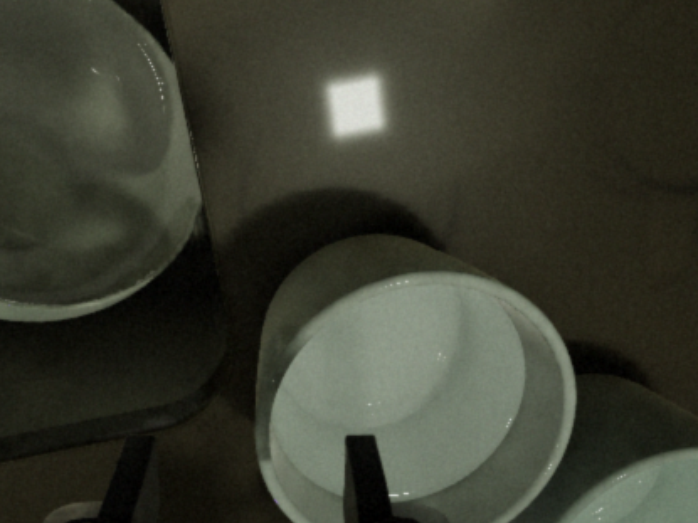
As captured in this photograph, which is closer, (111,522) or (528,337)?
(111,522)

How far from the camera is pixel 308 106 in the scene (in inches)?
10.10

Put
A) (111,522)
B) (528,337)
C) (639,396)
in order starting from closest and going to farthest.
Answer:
1. (111,522)
2. (528,337)
3. (639,396)

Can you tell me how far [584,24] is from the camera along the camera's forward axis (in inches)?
10.47

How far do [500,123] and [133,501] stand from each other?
0.575 feet

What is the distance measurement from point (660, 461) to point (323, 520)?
0.100 meters

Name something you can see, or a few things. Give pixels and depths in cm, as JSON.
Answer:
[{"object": "white round dish", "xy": [27, 89], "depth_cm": 38.3}]

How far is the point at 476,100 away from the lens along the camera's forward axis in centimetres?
26.7

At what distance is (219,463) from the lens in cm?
28.9

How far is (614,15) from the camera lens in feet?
0.876

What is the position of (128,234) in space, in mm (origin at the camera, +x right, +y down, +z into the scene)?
(-112, -13, 392)

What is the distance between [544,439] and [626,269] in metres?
0.090

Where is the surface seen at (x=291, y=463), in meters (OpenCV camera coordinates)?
(-0.018, 0.063, 0.239)

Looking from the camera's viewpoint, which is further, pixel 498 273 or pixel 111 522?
pixel 498 273

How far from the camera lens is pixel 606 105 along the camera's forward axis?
0.904 ft

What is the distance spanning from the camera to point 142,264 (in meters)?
0.376

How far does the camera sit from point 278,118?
0.256 meters

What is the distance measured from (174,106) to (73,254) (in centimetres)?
8.9
